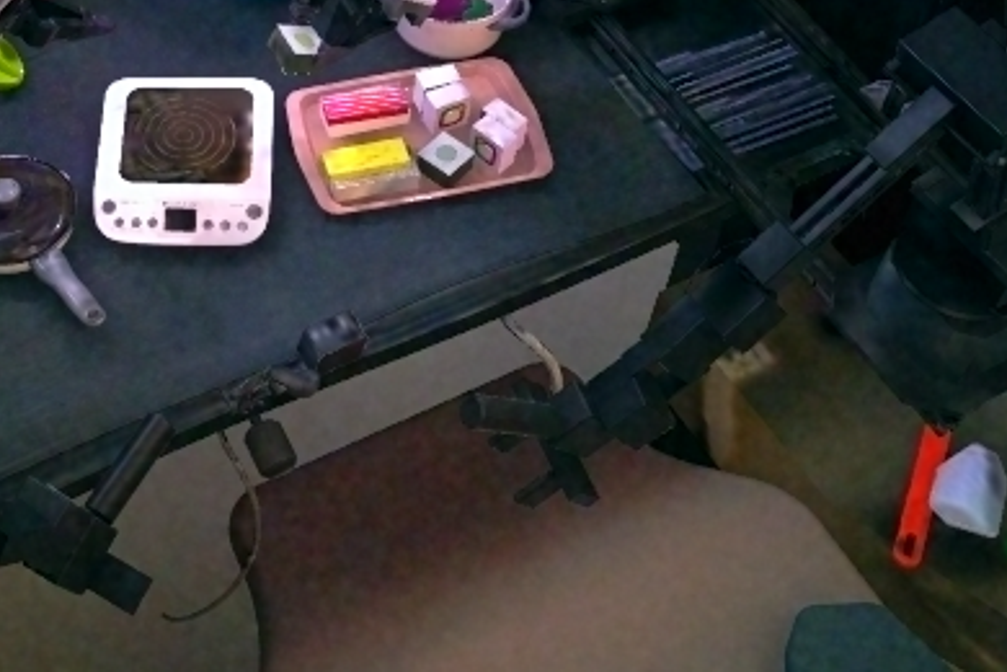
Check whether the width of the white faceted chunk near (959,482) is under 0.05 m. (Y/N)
N
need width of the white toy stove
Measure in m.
Roughly 0.15 m
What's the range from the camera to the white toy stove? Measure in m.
Roughly 1.46 m
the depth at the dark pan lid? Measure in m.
Roughly 1.40 m
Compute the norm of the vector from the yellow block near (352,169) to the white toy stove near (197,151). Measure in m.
Roughly 0.14 m
